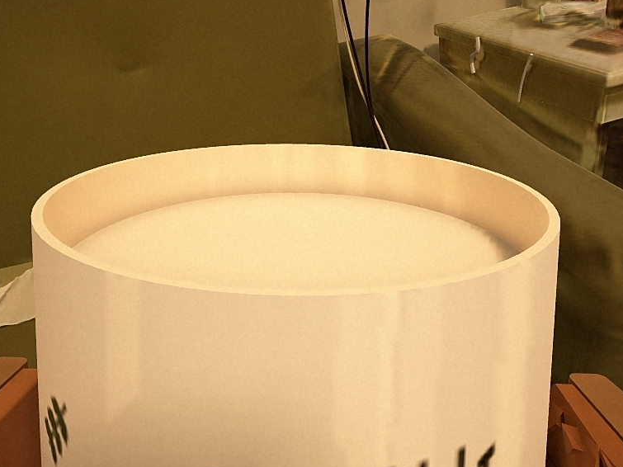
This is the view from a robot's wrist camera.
front-most of the surface at [525, 264], the surface at [391, 158] - The surface at [525, 264].
real distance the surface at [334, 266] to the surface at [525, 264] - 2.2 cm.
distance from camera to the surface at [94, 375] - 3.9 cm.
